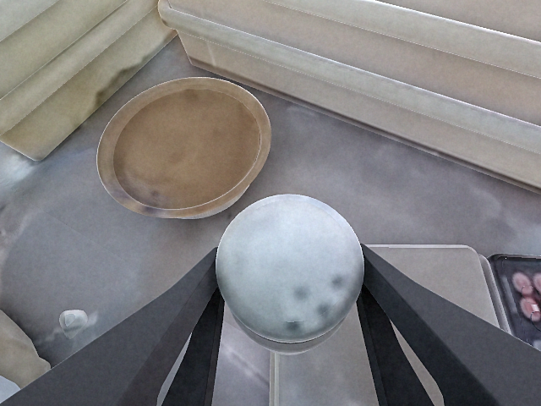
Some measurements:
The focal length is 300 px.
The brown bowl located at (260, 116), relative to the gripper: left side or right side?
Left
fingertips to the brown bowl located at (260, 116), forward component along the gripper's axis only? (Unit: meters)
Approx. 0.187 meters
